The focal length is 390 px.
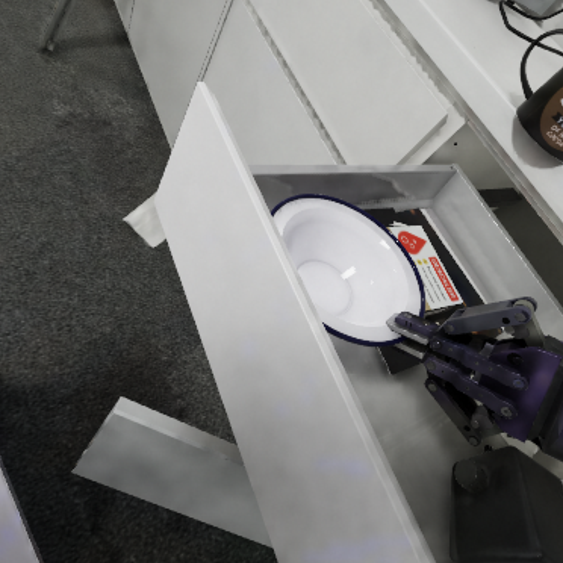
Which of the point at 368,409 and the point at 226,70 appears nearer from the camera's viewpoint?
the point at 368,409

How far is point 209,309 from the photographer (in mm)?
343

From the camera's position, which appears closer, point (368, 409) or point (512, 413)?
point (512, 413)

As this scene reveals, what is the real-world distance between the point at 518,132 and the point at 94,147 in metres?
1.21

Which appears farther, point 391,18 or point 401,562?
point 391,18

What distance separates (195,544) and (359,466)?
2.754 feet

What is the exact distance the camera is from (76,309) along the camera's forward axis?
97.6cm

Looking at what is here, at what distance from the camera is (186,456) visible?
1.297ft

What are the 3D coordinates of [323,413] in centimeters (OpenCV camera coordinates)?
(2.4, 7.7, 24.1)

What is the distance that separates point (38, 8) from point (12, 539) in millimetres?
1866

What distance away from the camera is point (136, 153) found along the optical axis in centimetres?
129.2

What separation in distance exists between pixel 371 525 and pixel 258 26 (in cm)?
92.0

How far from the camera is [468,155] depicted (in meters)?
0.61

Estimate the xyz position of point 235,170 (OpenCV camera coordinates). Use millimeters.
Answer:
(-34, -82, 272)

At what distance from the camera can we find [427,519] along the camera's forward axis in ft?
1.22

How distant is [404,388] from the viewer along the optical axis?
43.1 centimetres

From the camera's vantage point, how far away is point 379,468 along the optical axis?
0.21 meters
